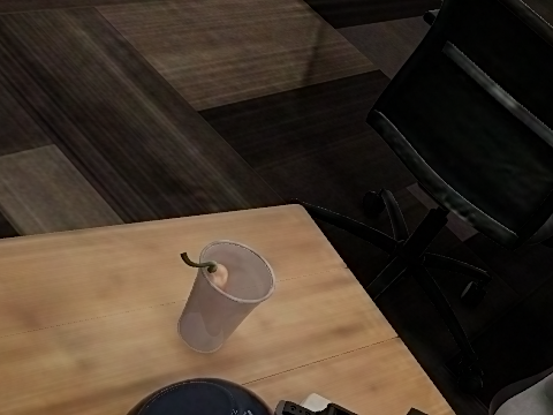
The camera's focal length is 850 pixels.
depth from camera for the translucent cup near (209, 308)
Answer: Around 1.07 m.
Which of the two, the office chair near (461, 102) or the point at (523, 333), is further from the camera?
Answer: The point at (523, 333).
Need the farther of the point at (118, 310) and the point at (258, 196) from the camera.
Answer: The point at (258, 196).
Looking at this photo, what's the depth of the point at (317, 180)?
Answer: Around 2.49 m.
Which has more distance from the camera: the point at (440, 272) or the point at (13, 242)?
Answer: The point at (440, 272).
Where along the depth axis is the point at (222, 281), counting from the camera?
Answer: Around 1.06 m.
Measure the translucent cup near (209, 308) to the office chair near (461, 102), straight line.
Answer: Around 0.86 m.
